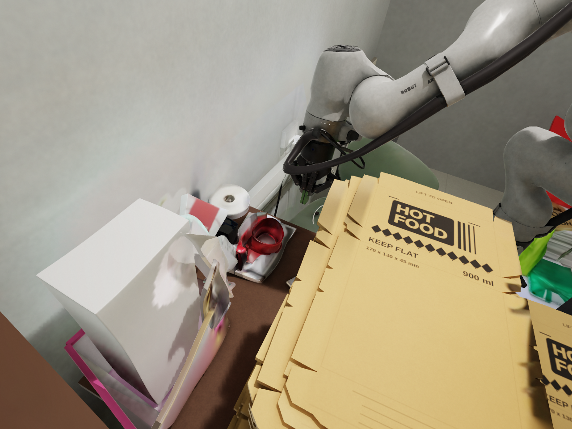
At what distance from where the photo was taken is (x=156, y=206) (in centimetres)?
50.0

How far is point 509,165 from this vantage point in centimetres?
79.1

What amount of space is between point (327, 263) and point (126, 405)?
378 millimetres

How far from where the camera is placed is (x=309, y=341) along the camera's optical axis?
0.981 ft

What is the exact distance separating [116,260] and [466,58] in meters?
0.59

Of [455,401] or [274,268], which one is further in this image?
[274,268]

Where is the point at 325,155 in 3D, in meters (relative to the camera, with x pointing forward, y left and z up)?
(0.698, -0.087, 0.129)

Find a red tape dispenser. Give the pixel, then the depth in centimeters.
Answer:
[259,221], 85.1 centimeters

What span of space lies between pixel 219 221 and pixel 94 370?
1.096ft

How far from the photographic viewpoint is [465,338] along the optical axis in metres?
0.32

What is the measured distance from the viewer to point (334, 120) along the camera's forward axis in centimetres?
64.5

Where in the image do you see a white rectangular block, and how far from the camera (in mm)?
(127,259), 429 mm

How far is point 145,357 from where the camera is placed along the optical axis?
0.50 meters

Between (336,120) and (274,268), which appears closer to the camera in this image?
(336,120)

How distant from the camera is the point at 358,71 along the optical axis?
0.60 metres

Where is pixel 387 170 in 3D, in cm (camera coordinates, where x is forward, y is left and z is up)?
(136.2, -43.0, 18.7)

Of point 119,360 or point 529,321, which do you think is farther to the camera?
point 119,360

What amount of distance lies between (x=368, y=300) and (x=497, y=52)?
0.44 metres

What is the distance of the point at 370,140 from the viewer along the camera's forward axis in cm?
135.8
